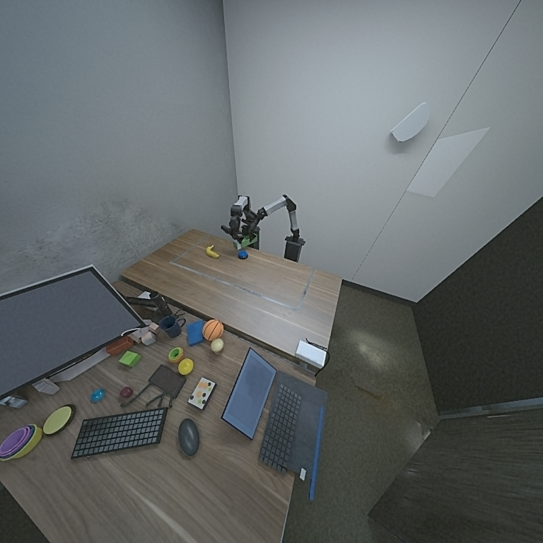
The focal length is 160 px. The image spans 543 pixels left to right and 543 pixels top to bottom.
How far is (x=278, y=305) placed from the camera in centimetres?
105.1

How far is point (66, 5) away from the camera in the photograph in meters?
0.675

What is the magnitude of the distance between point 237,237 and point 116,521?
128.1 cm

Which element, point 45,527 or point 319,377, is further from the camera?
point 319,377

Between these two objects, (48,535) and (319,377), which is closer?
(48,535)

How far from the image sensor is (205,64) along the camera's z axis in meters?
1.250

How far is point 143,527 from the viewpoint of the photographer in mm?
497

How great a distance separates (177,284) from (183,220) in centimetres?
72.2

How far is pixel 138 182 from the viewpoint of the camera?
43.70 inches

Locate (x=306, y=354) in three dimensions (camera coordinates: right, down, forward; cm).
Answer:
(17.3, 41.1, 80.3)

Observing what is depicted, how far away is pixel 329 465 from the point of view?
3.817 ft

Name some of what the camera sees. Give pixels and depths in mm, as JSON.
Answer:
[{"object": "white power box", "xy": [313, 351], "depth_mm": 814}, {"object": "computer keyboard", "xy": [146, 434], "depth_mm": 620}, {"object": "blue block", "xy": [195, 336], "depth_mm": 896}]

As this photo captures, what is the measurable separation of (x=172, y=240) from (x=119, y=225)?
16.39 inches

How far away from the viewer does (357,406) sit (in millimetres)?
1416

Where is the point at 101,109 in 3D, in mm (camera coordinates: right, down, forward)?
(-896, -851, 855)

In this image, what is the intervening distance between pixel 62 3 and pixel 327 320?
1.873 metres

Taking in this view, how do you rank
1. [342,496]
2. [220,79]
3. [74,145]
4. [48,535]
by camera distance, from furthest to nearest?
[220,79]
[342,496]
[74,145]
[48,535]

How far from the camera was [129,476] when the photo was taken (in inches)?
22.14
